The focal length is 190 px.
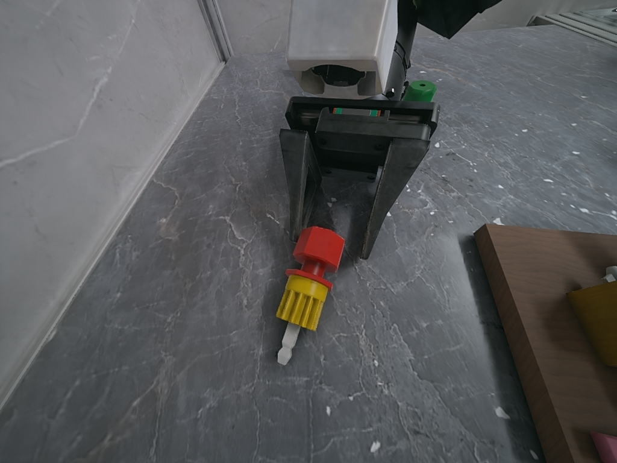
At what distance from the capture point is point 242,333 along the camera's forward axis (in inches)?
5.19

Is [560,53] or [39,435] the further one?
[560,53]

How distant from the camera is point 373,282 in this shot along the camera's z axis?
0.144 meters

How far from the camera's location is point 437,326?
0.125 meters

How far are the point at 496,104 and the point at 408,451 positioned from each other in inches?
15.10

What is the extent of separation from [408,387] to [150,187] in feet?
0.985

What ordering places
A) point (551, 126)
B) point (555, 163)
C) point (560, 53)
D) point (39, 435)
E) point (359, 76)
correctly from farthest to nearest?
point (560, 53)
point (551, 126)
point (555, 163)
point (39, 435)
point (359, 76)

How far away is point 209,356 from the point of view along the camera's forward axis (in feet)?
0.413

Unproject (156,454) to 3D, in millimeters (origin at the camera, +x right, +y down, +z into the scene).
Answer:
(-82, 120, 103)

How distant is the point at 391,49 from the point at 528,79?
405mm

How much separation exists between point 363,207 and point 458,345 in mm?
120

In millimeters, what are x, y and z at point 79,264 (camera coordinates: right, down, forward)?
(-221, 32, 185)

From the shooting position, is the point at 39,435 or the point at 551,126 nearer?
the point at 39,435

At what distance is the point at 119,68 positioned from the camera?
0.233m

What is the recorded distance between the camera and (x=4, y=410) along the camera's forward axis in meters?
0.119

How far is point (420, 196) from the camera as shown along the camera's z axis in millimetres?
184

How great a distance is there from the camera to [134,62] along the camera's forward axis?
25.2cm
